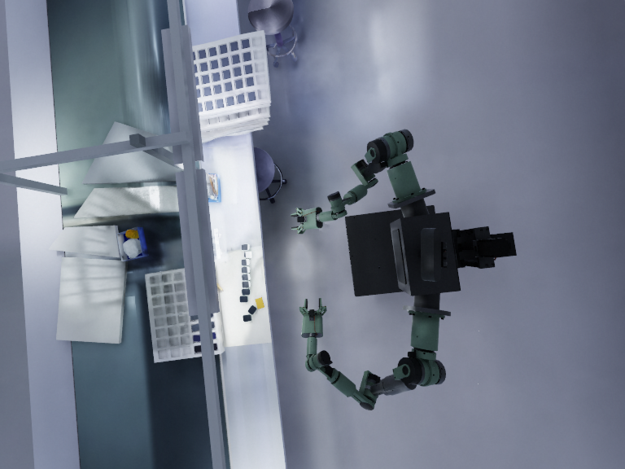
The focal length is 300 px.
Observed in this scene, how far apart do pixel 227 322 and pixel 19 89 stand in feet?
6.253

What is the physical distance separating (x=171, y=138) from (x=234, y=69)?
0.576 meters

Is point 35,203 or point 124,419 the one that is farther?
point 35,203

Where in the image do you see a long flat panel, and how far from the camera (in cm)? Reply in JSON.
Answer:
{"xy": [152, 195], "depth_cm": 169.1}

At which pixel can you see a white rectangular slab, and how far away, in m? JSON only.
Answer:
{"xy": [94, 293], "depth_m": 1.685}

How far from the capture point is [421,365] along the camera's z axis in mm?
1024

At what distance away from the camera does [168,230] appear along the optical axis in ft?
5.538

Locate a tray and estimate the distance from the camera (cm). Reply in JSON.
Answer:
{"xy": [175, 344], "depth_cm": 159.0}

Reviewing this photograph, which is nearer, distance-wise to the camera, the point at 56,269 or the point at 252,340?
the point at 252,340

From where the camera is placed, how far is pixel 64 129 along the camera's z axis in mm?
1780

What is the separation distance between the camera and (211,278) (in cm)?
123.5

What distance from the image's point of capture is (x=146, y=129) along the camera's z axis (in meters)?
1.731

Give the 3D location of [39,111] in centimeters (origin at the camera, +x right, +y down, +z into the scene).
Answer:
(-164.1, -74.3, 182.1)

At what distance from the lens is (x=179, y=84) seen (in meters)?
1.259

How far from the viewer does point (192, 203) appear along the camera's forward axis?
122.8 cm

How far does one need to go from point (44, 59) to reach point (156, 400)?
2.127 meters

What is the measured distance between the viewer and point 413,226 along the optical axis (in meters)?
1.042

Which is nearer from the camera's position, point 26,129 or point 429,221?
point 429,221

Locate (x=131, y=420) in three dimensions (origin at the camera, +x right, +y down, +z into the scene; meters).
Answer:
(-0.988, 1.019, 1.653)

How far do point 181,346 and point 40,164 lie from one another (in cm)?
103.8
